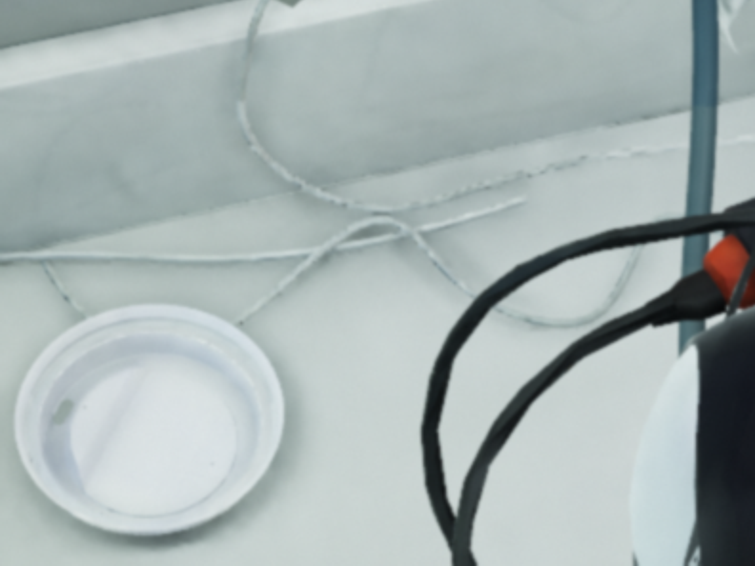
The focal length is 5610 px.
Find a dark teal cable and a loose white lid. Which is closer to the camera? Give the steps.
Dark teal cable: pixel (715, 10), depth ~ 179.2 cm
Loose white lid: pixel (195, 414), depth ~ 197.6 cm
Comparison: 179.2 < 197.6
Closer to the camera: dark teal cable
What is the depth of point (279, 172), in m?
2.02
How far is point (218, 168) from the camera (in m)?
2.01
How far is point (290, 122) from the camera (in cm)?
199.9
